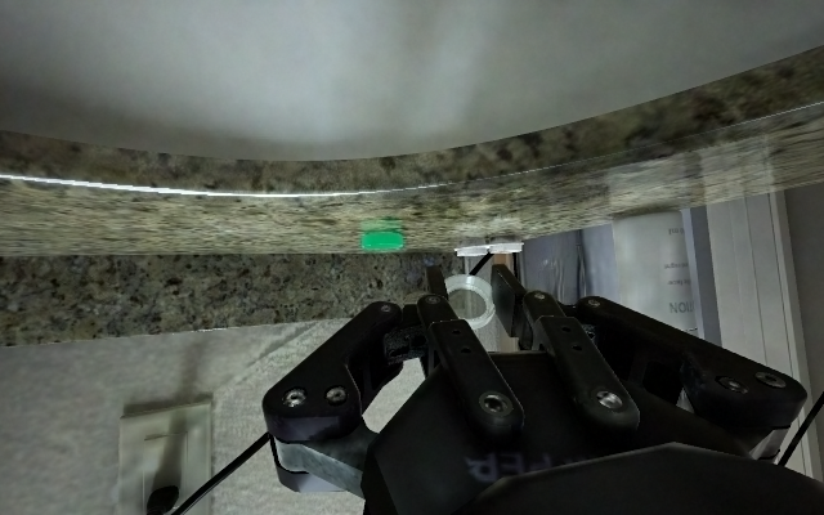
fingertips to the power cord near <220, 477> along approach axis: 1.6 cm
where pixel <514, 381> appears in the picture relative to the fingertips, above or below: Below
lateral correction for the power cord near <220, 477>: Left: 17.1 cm
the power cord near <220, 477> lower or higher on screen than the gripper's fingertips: Lower
